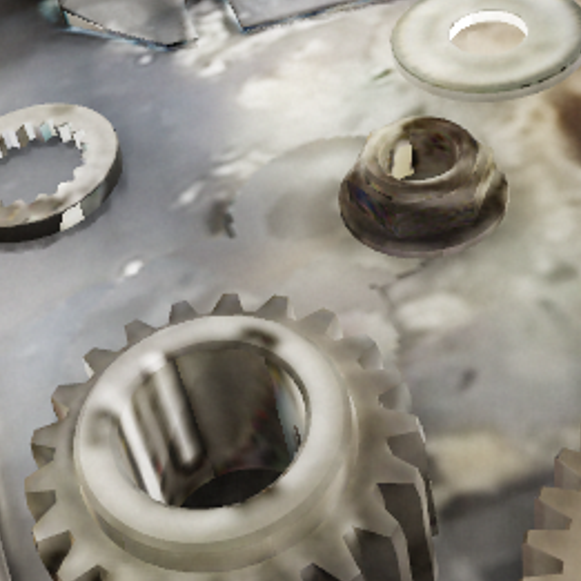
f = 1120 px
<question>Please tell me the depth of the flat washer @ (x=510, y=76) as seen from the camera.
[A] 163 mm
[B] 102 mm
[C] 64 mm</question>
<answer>[A] 163 mm</answer>
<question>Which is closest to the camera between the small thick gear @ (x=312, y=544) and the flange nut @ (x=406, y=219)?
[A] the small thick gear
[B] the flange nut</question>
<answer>[A] the small thick gear</answer>
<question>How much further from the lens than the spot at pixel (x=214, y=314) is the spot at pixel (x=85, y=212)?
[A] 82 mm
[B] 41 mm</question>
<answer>[B] 41 mm</answer>
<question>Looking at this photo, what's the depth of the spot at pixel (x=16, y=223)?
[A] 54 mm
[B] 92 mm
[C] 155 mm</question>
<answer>[C] 155 mm</answer>
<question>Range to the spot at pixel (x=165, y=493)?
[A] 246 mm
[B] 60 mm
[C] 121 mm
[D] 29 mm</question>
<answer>[C] 121 mm</answer>
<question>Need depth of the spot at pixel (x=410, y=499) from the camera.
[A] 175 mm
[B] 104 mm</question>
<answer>[B] 104 mm</answer>
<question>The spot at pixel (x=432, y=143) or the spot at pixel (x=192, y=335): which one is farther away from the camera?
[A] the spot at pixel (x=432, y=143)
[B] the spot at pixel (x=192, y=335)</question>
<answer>[A] the spot at pixel (x=432, y=143)</answer>
